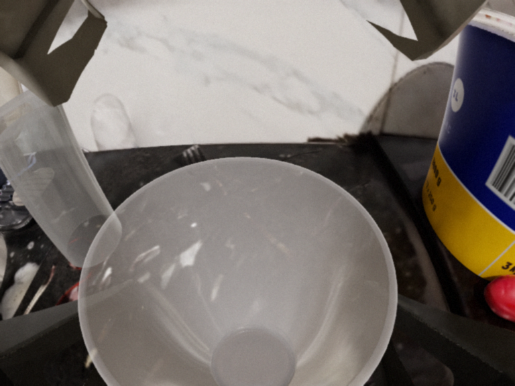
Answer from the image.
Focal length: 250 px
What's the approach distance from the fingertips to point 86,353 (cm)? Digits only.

1.1

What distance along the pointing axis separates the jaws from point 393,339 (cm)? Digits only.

2.4

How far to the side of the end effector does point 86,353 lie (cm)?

left 12.0

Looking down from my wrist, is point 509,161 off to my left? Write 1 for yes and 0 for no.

0

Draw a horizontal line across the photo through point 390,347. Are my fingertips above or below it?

above

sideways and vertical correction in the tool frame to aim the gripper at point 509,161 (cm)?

right 15.6, then up 5.6

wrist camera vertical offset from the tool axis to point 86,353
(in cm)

down 8.1

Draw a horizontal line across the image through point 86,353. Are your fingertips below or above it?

above

